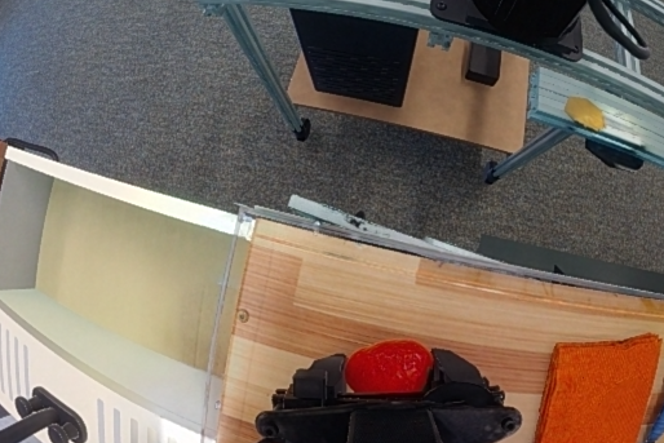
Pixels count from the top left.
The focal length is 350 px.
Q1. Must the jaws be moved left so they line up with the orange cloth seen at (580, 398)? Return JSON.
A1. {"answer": false}

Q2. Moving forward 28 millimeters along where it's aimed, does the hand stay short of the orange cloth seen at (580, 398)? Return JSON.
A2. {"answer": false}

